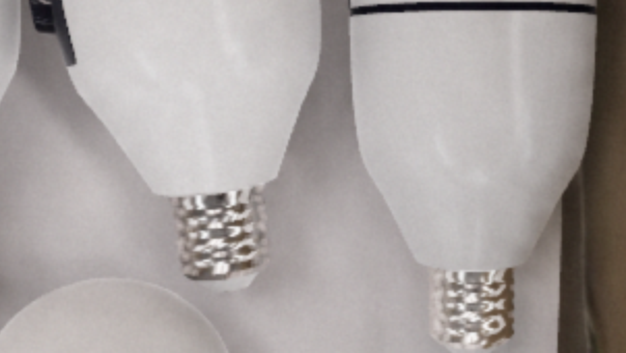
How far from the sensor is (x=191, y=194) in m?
0.232

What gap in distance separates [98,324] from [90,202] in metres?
0.058

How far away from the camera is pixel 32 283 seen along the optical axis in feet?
0.907

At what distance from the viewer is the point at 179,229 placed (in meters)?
0.241

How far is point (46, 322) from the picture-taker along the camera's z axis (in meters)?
0.229

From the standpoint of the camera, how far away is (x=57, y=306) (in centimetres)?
23.4

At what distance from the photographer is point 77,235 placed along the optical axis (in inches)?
10.88

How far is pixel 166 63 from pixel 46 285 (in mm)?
96

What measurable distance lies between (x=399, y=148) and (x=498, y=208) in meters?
0.029

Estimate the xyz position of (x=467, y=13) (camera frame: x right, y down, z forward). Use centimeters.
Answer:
(3.6, -3.8, 21.7)

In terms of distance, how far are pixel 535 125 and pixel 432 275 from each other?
2.19 inches

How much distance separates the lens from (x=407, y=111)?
8.93 inches

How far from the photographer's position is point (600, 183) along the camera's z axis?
271 mm

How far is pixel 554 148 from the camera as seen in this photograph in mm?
226

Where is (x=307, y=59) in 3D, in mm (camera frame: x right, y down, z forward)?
(-1, -29, 231)

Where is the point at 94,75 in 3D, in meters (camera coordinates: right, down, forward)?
(-0.049, -0.023, 0.221)
